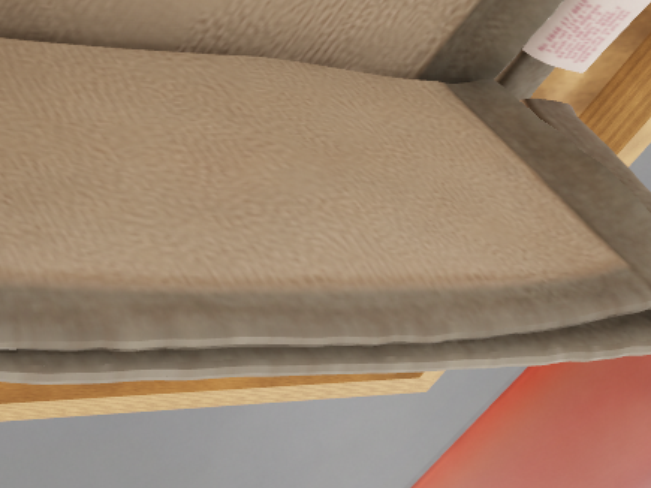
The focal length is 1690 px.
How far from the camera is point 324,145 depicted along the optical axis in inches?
12.68

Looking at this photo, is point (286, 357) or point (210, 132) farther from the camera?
point (210, 132)

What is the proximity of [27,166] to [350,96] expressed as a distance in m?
0.091

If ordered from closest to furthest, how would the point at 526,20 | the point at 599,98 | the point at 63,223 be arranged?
1. the point at 63,223
2. the point at 526,20
3. the point at 599,98

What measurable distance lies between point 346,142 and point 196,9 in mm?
41

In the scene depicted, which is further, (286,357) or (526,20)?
(526,20)

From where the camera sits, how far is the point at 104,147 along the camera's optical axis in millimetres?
292

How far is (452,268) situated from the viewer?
1.003ft

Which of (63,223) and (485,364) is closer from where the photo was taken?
(63,223)

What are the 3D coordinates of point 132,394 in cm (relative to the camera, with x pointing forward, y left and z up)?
(43.8, 4.9, -3.8)

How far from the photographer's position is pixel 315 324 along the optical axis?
0.902 feet

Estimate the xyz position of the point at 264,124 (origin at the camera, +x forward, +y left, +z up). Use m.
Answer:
(0.320, 0.012, 0.023)

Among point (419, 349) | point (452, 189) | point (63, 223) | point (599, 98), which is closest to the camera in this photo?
point (63, 223)

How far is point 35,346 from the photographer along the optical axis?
0.242 meters

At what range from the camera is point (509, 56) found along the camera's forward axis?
37.9cm

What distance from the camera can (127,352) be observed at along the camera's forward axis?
25.4cm

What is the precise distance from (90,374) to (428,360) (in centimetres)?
6.5

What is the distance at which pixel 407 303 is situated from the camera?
0.955 ft

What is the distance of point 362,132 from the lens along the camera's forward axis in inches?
13.19

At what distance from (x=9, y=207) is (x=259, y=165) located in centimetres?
5.8

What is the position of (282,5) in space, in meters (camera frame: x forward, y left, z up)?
(0.344, 0.009, 0.049)

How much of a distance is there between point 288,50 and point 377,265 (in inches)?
3.11

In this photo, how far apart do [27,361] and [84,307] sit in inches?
0.55
